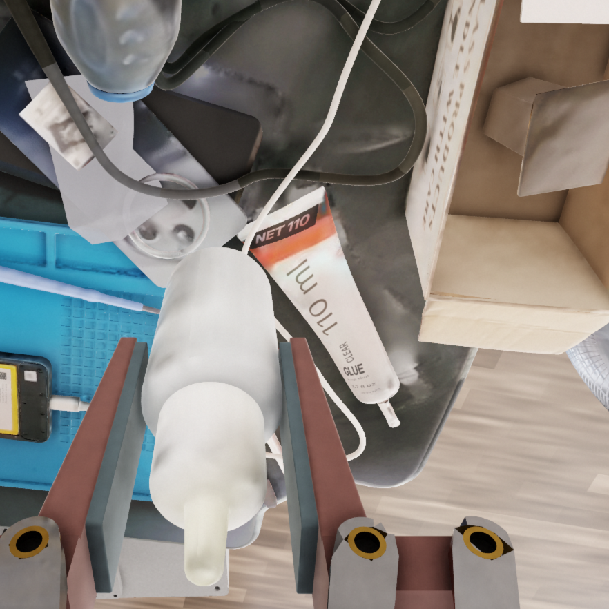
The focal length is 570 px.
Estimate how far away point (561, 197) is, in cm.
36.0
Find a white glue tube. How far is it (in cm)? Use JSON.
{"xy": [282, 240], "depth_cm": 36.8}
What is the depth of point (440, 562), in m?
0.09
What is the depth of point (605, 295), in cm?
29.0
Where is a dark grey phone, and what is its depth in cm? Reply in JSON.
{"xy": [219, 148], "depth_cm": 33.8}
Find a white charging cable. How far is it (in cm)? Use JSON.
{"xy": [299, 166], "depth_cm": 32.5}
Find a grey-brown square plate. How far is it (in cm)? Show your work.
Position in the image: (581, 128)
Opposite edges: (571, 87), (588, 185)
Size in pixels = √((588 - 571)² + (185 - 87)²) = 99 px
Physical size ≈ 4.6 cm
Depth = focal length × physical size / size in pixels = 570 × 4.6 / 99 = 26.5 cm
